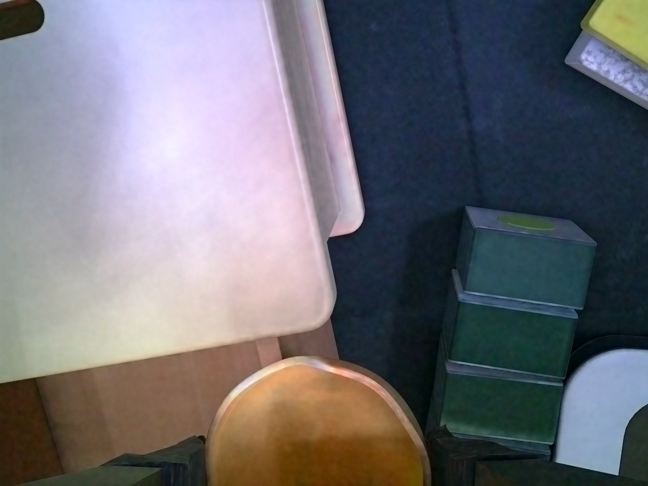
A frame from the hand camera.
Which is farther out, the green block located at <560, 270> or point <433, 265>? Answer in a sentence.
Of the green block located at <560, 270> and point <433, 265>, the one sitting further away is point <433, 265>.

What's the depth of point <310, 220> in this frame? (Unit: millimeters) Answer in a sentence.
In camera coordinates, point <310, 220> has a depth of 156 millimeters.

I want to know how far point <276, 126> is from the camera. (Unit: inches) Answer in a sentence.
The depth of point <276, 126> is 6.0 inches.

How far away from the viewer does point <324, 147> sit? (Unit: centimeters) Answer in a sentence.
Point <324, 147> is at a depth of 24.1 centimeters.

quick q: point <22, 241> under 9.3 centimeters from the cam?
No.

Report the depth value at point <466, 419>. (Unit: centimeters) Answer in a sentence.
Point <466, 419> has a depth from the camera of 24.0 centimeters.

